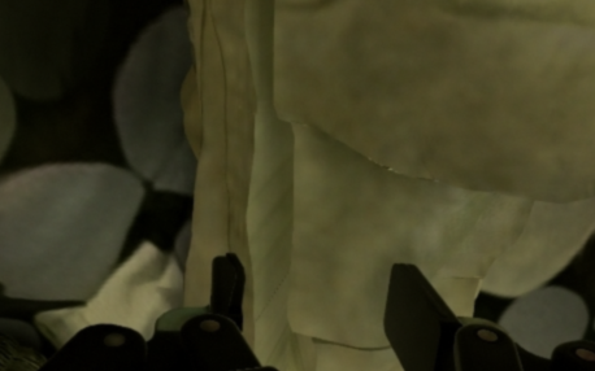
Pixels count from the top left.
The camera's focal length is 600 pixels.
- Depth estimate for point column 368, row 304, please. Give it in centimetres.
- 19.8 cm
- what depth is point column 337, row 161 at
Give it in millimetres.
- 178 mm
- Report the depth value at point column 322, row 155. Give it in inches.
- 7.1 in
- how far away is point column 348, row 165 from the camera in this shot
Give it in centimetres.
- 17.7 cm
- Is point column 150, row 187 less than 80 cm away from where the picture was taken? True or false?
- True
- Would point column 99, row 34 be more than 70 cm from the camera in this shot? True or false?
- False
